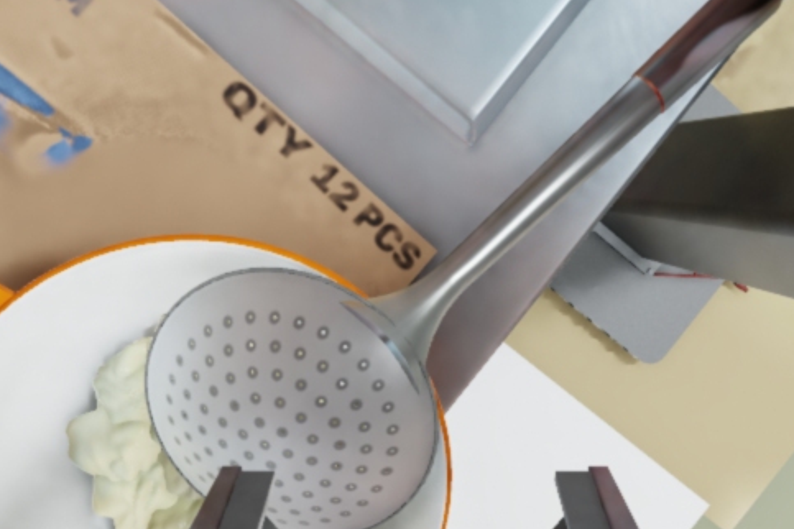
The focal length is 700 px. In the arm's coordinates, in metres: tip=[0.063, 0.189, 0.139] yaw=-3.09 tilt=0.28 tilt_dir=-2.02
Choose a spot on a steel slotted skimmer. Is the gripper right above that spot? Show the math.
Steel slotted skimmer: at (400, 332)
Where the gripper would land: (380, 364)
Gap right in the picture: about 0.008 m
Gap up in the picture: about 0.012 m
Picture right, in the arm's axes = (cos(yaw), sin(yaw)) = (cos(-3.09), sin(-3.09)) = (-0.999, -0.052)
Picture up, in the arm's axes = (-sin(yaw), cos(yaw)) = (0.052, -0.999)
Move = gap right * picture right + gap up * picture up = 0.008 * (-0.999, -0.052) + 0.012 * (0.052, -0.999) = (-0.007, -0.012) m
Target = tip + move = (0.063, 0.189) + (-0.007, -0.012) = (0.056, 0.177) m
Length of the move = sqrt((-0.007)^2 + (-0.012)^2) = 0.014 m
Lined up (within 0.02 m)? 0.014 < 0.02, so yes
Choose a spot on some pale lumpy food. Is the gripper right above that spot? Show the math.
Pale lumpy food: at (137, 495)
Where the gripper would land: (380, 364)
Gap right in the picture: about -0.105 m
Gap up in the picture: about -0.070 m
Picture right, in the arm's axes = (cos(yaw), sin(yaw)) = (cos(-3.09), sin(-3.09)) = (-0.999, -0.052)
Picture up, in the arm's axes = (-sin(yaw), cos(yaw)) = (0.052, -0.999)
Move = gap right * picture right + gap up * picture up = -0.105 * (-0.999, -0.052) + (-0.070) * (0.052, -0.999) = (0.101, 0.075) m
Target = tip + move = (0.063, 0.189) + (0.101, 0.075) = (0.164, 0.264) m
Length of the move = sqrt(0.101^2 + 0.075^2) = 0.126 m
Lined up (within 0.02 m)? 0.126 >= 0.02, so no
